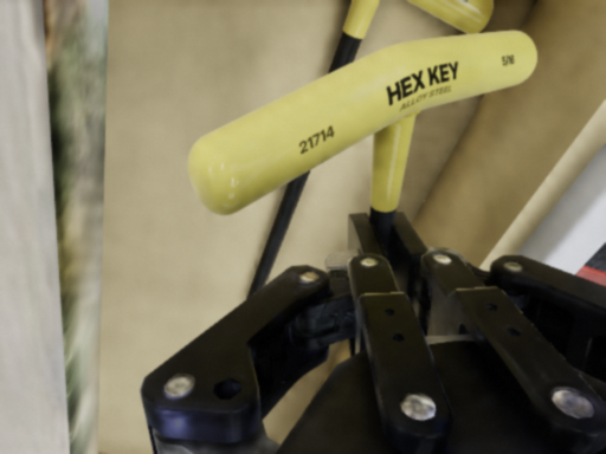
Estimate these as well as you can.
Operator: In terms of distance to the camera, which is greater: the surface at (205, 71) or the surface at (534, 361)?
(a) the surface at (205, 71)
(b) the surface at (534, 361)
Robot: a
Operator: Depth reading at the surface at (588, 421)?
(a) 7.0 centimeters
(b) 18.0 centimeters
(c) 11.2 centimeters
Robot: a
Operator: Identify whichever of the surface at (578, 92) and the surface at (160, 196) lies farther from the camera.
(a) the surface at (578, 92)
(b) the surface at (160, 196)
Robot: b
